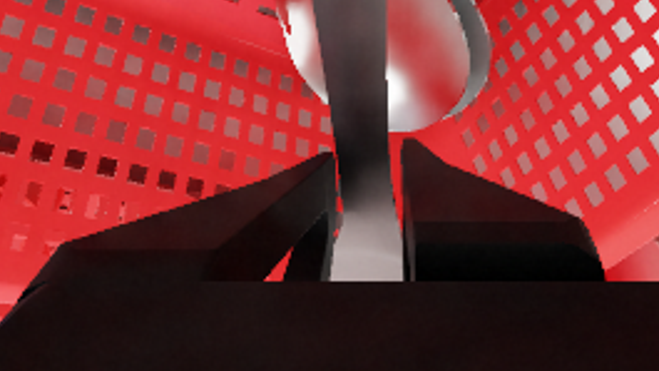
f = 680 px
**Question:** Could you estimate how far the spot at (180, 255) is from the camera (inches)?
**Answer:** 3.0 inches or so.

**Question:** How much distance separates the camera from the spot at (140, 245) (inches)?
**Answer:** Maybe 3.1 inches.

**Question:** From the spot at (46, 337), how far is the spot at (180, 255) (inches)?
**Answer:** 0.6 inches or so.

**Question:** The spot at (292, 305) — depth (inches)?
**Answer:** The spot at (292, 305) sits about 2.7 inches away.

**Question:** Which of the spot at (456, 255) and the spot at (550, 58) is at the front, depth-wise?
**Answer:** It looks like the spot at (456, 255) is nearer.

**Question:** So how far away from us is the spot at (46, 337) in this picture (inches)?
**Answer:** Somewhere near 2.8 inches.

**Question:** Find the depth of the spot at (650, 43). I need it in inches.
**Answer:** Looks like 9.2 inches.

